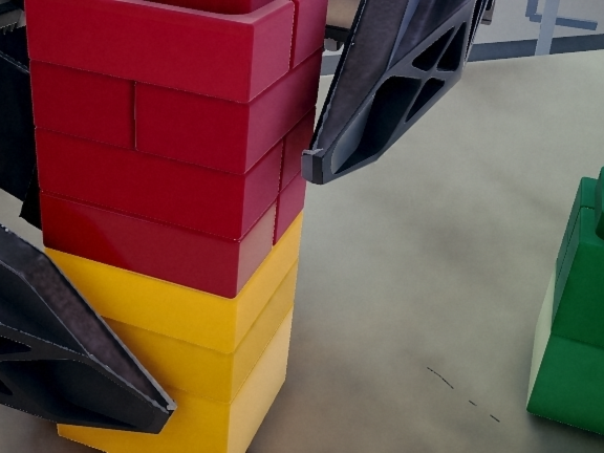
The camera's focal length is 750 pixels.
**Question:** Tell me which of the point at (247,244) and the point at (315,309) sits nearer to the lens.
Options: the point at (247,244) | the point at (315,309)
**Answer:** the point at (247,244)

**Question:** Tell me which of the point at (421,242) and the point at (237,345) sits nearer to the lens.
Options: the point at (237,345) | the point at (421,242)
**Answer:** the point at (237,345)

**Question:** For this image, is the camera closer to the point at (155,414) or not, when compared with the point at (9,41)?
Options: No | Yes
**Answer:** Yes

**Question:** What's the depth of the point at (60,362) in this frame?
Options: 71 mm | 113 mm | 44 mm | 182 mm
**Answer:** 113 mm

